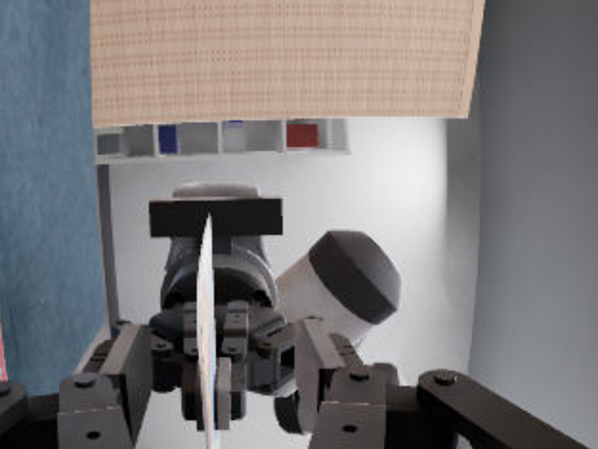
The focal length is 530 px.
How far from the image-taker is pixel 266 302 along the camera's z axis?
34.0 cm

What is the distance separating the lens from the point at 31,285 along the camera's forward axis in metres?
0.538

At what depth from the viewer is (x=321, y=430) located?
84 mm

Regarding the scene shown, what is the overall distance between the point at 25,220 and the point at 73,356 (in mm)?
249

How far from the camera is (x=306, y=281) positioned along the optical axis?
460 millimetres

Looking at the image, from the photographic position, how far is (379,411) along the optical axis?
0.294 feet

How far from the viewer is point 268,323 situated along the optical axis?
0.303 meters

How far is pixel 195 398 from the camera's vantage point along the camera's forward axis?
0.685ft

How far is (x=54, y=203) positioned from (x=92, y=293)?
0.231 meters

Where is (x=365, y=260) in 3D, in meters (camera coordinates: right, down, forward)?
(0.058, 0.031, 0.452)

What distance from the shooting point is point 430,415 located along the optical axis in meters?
0.107

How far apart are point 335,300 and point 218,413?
9.72 inches

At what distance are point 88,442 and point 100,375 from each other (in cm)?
3.6

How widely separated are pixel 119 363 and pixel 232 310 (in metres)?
0.181

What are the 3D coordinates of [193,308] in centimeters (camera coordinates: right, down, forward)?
(-6.0, 4.9, 29.8)

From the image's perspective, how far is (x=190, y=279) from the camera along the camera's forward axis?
1.079 ft

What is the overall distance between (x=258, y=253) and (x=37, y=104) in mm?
375

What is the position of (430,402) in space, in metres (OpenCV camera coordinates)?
(0.029, 0.037, 0.106)
